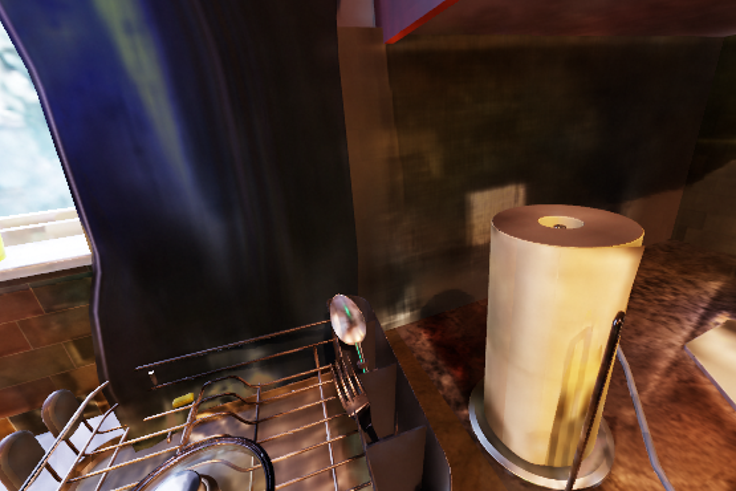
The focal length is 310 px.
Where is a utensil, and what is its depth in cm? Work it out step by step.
Location: (350, 331)
Endpoints: (339, 294), (361, 362)
Size in pixels = √((361 - 339)² + (362 - 294)²) = 71 px
True size ≈ 8.8 cm
Distance from the camera = focal length × true size / size in pixels = 310 × 8.8 / 71 = 38.4 cm
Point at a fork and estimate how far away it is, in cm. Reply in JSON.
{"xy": [361, 401], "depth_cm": 28.3}
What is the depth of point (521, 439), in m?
0.35
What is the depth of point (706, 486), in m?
0.34
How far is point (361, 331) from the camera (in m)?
0.38
